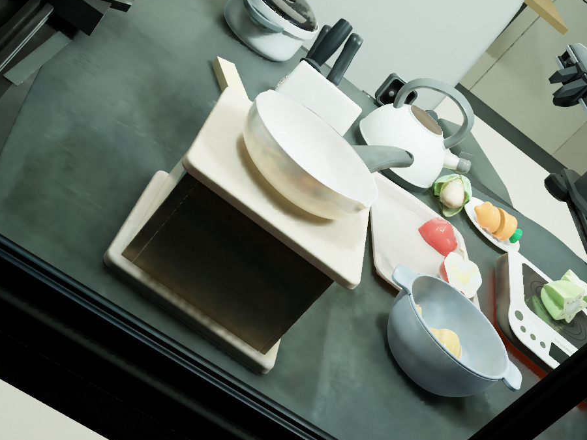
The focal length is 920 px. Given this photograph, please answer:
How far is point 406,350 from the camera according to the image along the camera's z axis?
80.9 cm

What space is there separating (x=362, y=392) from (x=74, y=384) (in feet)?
0.792

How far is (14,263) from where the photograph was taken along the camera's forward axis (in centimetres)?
57.8

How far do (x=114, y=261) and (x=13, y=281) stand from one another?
0.288ft

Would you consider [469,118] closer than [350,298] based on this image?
No

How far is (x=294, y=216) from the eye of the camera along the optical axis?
25.78 inches

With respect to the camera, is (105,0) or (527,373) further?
(527,373)

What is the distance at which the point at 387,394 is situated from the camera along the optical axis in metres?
0.787

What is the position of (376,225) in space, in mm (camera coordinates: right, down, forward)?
(88, 6, 981)

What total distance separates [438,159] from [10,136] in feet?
1.956

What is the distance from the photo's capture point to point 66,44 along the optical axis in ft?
2.817

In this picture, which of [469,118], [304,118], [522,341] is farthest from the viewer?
[469,118]

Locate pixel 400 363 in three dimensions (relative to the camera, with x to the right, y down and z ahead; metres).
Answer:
(0.096, 0.129, 0.826)

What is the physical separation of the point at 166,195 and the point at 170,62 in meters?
0.362

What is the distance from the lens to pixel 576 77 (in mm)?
1333

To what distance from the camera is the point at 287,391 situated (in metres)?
0.698

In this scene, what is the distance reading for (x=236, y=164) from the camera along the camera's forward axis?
65.3 centimetres
